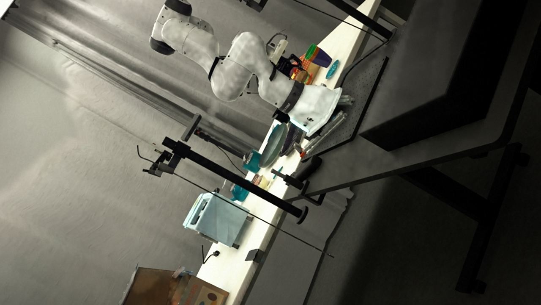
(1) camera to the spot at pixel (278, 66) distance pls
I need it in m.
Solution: 2.30 m
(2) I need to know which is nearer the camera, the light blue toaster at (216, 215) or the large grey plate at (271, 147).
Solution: The light blue toaster
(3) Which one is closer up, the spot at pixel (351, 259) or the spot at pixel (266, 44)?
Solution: The spot at pixel (266, 44)
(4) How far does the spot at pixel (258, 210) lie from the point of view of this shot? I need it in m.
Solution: 2.29 m
